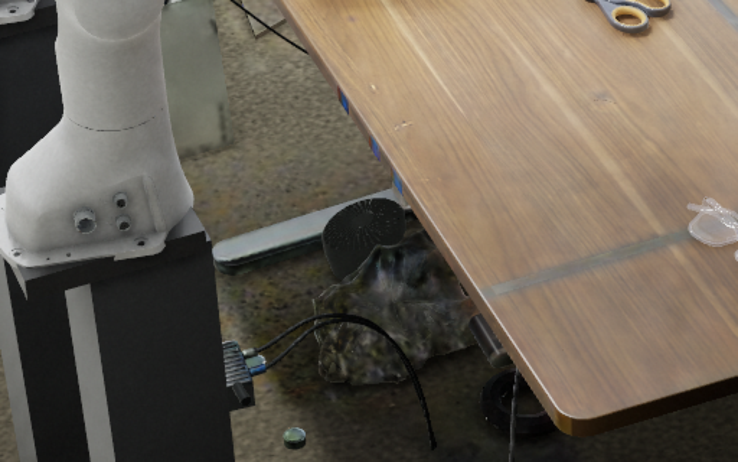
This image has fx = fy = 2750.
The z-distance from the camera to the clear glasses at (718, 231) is two hundred ninety-six centimetres.
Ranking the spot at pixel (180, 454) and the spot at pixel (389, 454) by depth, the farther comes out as the spot at pixel (389, 454).
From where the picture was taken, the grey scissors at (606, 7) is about three hundred twenty-nine centimetres away.
